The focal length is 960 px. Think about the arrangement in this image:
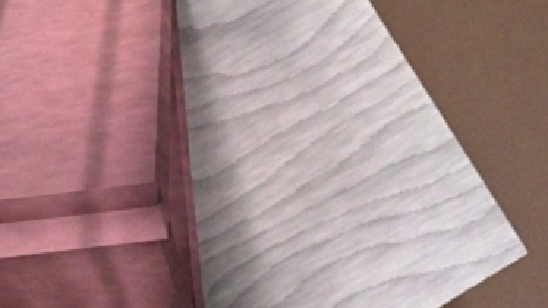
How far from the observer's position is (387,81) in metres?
0.157

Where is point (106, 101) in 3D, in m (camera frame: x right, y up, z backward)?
(-0.021, 0.006, -0.116)

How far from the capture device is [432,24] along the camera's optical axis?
0.760ft

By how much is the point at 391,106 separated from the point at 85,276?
0.220 ft

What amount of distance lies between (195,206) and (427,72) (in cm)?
9.4

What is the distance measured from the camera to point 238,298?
15.7cm

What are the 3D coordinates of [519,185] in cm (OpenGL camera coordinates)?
(5.8, -0.7, -23.1)

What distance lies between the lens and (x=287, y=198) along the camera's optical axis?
0.515 feet

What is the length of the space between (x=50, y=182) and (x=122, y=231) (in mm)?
11

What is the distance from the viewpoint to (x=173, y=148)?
149 millimetres

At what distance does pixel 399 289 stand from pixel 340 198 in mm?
17

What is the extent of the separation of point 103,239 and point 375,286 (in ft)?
0.225

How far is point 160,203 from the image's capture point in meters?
0.101

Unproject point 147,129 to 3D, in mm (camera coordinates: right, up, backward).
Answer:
(-15, 3, -111)

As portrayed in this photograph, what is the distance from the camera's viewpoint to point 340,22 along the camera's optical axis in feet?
0.517

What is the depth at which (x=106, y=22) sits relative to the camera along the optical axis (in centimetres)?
13.2

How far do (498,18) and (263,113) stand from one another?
96 millimetres

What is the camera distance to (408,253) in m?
0.157
